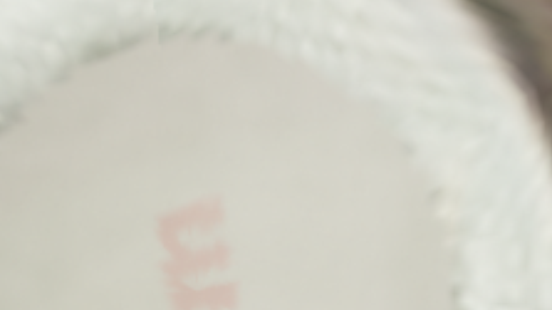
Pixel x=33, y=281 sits 7.7 cm from the camera.
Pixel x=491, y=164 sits 7.5 cm from the camera.
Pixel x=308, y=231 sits 7.5 cm from the camera.
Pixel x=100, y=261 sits 7.6 cm from the camera.
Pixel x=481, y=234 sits 7.5 cm from the camera.
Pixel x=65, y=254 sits 7.6 cm from the camera.
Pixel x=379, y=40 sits 7.5 cm from the camera.
